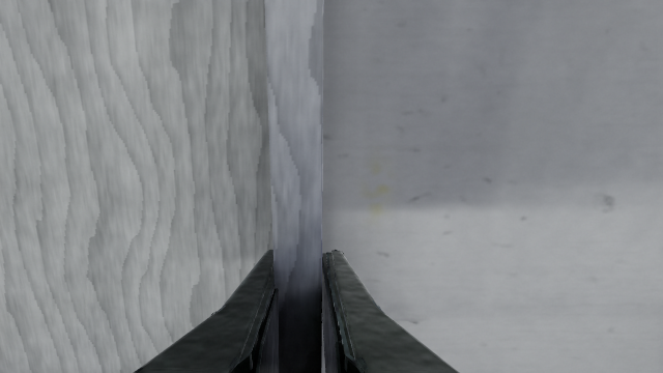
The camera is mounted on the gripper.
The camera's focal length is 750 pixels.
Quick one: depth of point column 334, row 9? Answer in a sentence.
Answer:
Point column 334, row 9 has a depth from the camera of 5.9 inches.
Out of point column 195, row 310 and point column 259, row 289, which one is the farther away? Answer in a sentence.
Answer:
Between point column 195, row 310 and point column 259, row 289, the one lying at greater depth is point column 195, row 310.
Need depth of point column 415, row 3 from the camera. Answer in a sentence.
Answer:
Point column 415, row 3 lies at roughly 5.9 inches from the camera.
